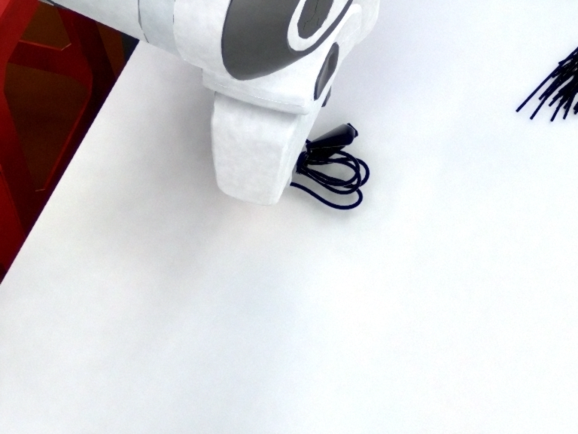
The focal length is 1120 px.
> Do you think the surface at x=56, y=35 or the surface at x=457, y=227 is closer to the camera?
Should be the surface at x=457, y=227.
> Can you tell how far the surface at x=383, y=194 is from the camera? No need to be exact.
Close to 79 centimeters.
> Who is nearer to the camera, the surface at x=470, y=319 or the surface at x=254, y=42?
It looks like the surface at x=254, y=42 is nearer.
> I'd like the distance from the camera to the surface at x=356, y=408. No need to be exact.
70 centimeters, roughly.
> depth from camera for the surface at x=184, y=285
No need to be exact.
It's roughly 74 centimeters from the lens.
